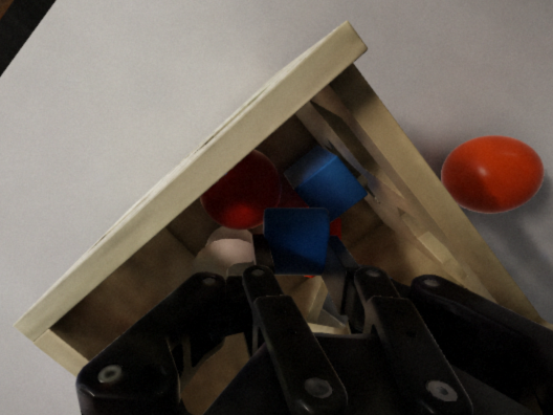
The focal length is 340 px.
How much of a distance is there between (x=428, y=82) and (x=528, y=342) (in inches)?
7.39

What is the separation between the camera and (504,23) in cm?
23.8

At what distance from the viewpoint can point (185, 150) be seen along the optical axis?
0.230 metres

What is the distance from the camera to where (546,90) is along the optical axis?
0.257 m

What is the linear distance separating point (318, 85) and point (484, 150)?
0.576 ft

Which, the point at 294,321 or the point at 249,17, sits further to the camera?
the point at 249,17

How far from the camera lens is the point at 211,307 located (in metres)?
0.113

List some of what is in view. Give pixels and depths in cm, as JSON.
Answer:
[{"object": "red-orange toy", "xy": [505, 174], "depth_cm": 22.0}, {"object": "blue block", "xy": [296, 235], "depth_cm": 16.1}]

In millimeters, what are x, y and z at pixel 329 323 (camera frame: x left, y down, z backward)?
(-41, 97, -288)

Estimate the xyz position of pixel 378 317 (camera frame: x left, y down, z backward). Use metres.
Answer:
(-0.028, 0.031, -0.100)

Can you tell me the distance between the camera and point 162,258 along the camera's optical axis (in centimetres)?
20.4

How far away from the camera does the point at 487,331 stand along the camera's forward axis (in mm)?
110

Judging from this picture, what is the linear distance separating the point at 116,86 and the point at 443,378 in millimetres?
226

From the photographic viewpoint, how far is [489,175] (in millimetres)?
222

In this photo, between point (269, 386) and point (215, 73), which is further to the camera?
point (215, 73)

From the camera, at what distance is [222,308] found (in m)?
0.115

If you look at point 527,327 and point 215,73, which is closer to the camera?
point 527,327
